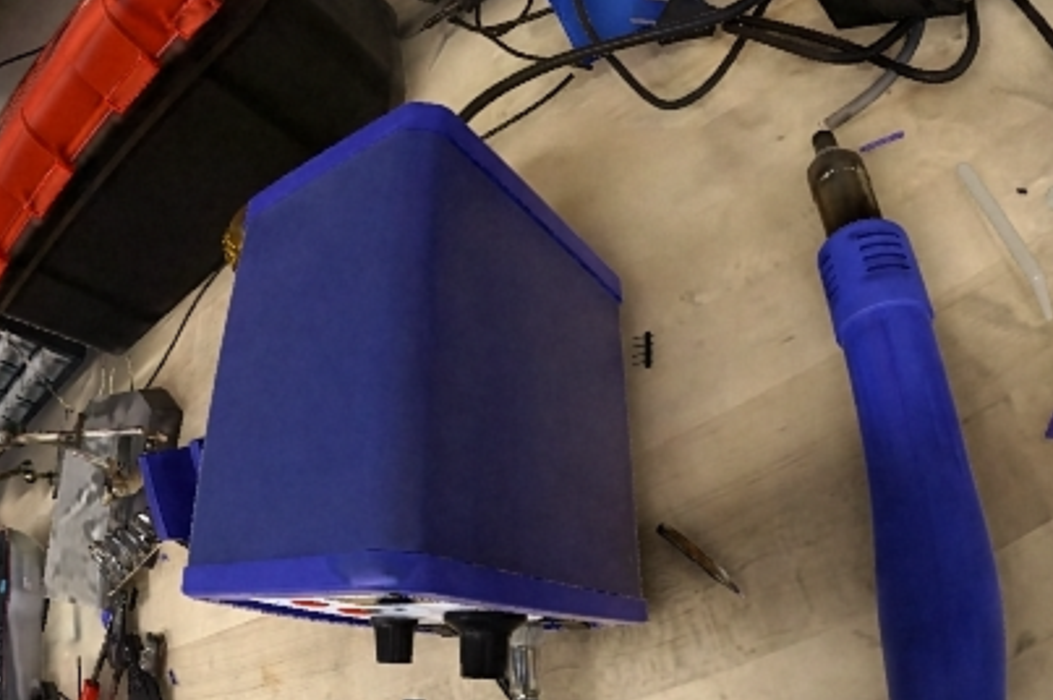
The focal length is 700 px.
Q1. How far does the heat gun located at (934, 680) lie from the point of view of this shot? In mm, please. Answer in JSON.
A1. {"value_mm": 138}

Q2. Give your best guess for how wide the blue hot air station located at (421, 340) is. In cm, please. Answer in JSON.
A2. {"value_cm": 15.6}

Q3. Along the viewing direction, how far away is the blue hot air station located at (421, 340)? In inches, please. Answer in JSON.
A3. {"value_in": 7.0}

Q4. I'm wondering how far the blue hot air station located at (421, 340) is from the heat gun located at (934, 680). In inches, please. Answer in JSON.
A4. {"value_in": 6.2}

